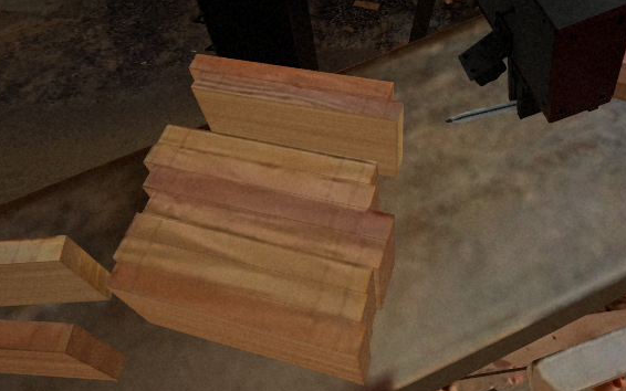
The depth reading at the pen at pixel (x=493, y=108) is 17.9 in.
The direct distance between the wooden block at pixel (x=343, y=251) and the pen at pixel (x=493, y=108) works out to 8.0 in.
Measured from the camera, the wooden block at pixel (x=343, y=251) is 14.1 in away.
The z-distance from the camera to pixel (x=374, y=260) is 13.8 in.
